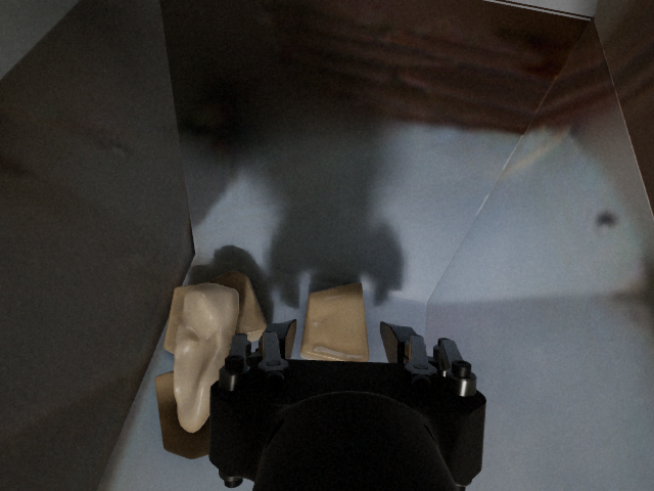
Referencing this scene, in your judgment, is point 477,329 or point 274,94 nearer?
point 477,329

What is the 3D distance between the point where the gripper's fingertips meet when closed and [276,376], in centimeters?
12.3

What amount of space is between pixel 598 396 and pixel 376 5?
0.907 ft

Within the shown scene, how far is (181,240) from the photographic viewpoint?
0.257 metres

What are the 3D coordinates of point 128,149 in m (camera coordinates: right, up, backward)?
(-0.132, 0.064, -0.227)

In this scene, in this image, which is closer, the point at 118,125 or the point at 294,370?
the point at 294,370

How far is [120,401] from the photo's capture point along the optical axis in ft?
0.694

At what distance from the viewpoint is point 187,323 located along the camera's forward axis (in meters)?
0.199

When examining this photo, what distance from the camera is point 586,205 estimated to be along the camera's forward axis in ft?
0.627

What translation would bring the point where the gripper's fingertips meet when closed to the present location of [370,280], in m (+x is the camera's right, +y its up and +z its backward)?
(0.026, 0.027, -0.032)

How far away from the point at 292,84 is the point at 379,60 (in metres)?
0.067

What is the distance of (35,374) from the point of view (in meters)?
0.177

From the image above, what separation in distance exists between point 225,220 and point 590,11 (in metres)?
0.308

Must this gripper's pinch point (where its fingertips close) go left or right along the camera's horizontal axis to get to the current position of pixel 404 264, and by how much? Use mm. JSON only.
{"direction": "right", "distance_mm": 52}

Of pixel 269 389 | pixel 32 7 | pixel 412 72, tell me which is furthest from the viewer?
pixel 412 72

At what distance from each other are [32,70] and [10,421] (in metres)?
0.182

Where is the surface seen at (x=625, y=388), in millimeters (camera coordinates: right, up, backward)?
(129, -61, -145)

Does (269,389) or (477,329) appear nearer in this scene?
(269,389)

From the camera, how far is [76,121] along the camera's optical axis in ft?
0.662

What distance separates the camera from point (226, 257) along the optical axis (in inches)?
10.50

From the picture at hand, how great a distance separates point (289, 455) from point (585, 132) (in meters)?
0.247

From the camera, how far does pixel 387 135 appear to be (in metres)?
0.255

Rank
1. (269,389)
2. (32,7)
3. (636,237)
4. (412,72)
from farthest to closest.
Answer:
(412,72), (32,7), (636,237), (269,389)

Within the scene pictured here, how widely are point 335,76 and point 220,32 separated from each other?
0.093 meters

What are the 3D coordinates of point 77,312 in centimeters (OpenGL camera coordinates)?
(-14.2, -3.8, -19.5)

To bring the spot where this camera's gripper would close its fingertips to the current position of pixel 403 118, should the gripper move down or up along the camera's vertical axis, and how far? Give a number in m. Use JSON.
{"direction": "up", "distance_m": 0.149}

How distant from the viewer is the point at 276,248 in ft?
0.867
